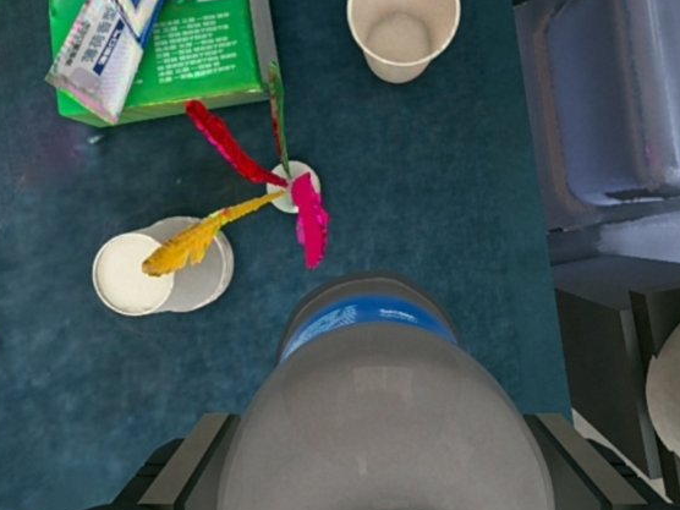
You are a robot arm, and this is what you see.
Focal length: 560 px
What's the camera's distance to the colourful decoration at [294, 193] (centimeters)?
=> Depth: 38.9 cm.
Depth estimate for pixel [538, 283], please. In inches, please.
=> Estimated at 17.4 in.
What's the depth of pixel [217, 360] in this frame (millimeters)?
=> It's about 460 mm away.
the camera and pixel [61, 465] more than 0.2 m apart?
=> Yes.
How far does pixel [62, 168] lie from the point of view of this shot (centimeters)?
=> 45.8 cm.
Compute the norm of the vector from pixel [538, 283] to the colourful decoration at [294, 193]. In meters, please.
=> Estimated: 0.208 m.
